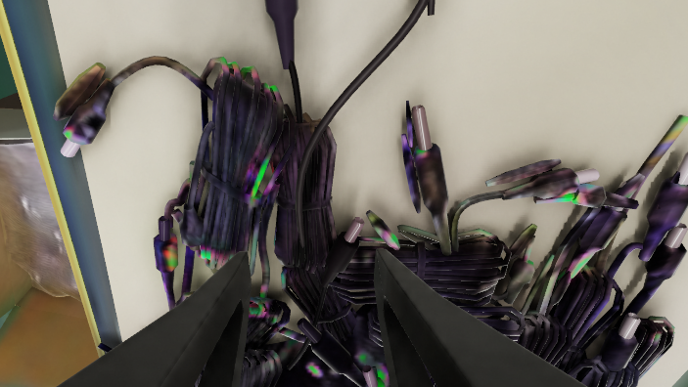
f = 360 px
Looking at the spot at pixel (538, 53) and the spot at pixel (372, 342), the one further back is the spot at pixel (372, 342).
The range from the camera to the black cord @ (298, 241) is 162 millimetres.
The range from the camera to the spot at pixel (594, 66) is 145 millimetres.
In this image, the depth of the spot at pixel (129, 12) is roughly 115 millimetres.
